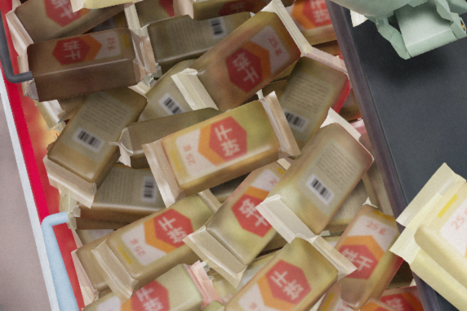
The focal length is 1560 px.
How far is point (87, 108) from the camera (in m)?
0.96
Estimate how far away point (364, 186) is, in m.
0.98
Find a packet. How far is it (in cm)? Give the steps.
Position in the image: (202, 82)
Opposite edges: (188, 103), (294, 23)
Span in pixels = sqrt((294 - 188)**2 + (103 - 23)**2) = 133 px
Real span ~ 8.6 cm
Depth = focal length * real span / span in pixels = 1560 * 8.6 / 133 = 100.9 cm
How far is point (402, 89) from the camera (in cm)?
81.9
